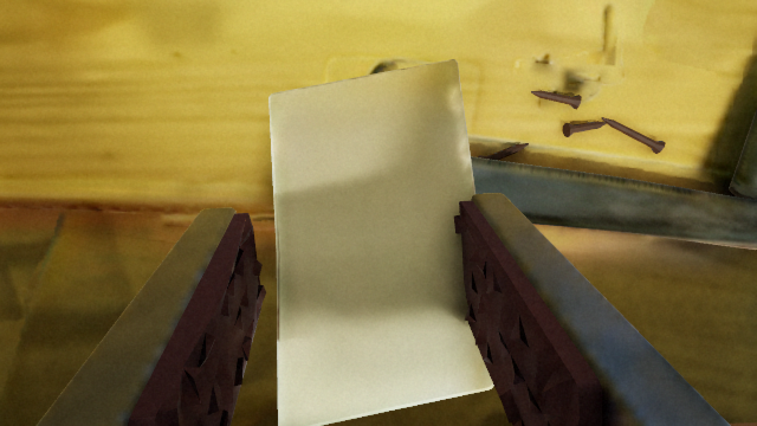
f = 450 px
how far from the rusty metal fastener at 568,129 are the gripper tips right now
Roughly 22.3 centimeters
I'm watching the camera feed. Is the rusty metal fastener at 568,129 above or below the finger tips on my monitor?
Above
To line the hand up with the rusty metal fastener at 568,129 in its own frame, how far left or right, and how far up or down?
Right by 12.7 centimeters; down by 2.6 centimeters
